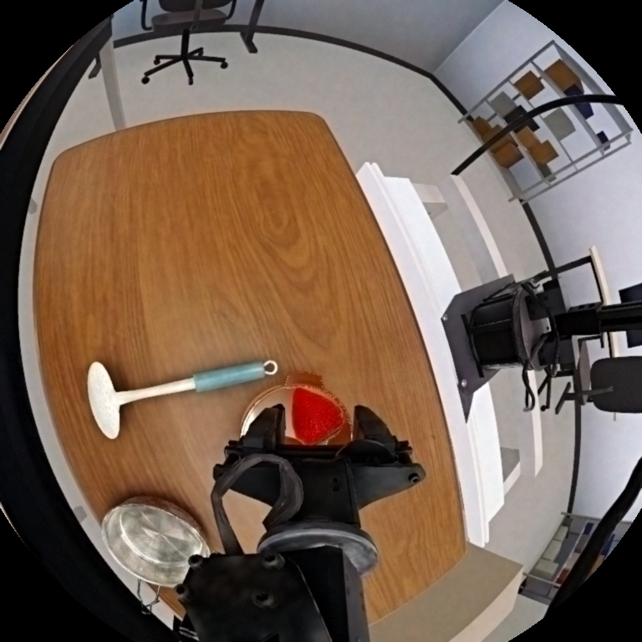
From where this photo was taken, how far away is the surface at [185, 550]?
A: 28.7 centimeters
B: 14.2 centimeters
B
Work out how far the silver metal pan near [160, 550] is from the white kitchen utensil near [107, 407].
A: 25.8 centimeters
B: 14.9 centimeters
B
What's the depth of the white kitchen utensil near [107, 407] in this frame?
A: 8.5 centimeters
B: 29.6 centimeters
C: 12.9 centimeters
D: 19.5 centimeters
C
Estimate the distance that separates the red strawberry near [321, 420] and the surface at [387, 588].
A: 11.6 centimeters
B: 18.6 centimeters
C: 47.9 centimeters
D: 29.8 centimeters
D
What's the camera's distance to the silver metal pan near [160, 550]?
A: 35.7 centimeters
B: 13.3 centimeters
C: 21.8 centimeters
D: 8.1 centimeters
B
What is the depth value of the red strawberry near [321, 420]?
A: 8.9 centimeters
B: 16.3 centimeters
C: 4.8 centimeters
B
checking depth order, the surface at [296, 269] or the surface at [532, 442] nearer the camera?
A: the surface at [296, 269]
B: the surface at [532, 442]
A
Say which is more distant from the camera: the surface at [387, 588] or the surface at [185, 557].
A: the surface at [185, 557]
B: the surface at [387, 588]
B
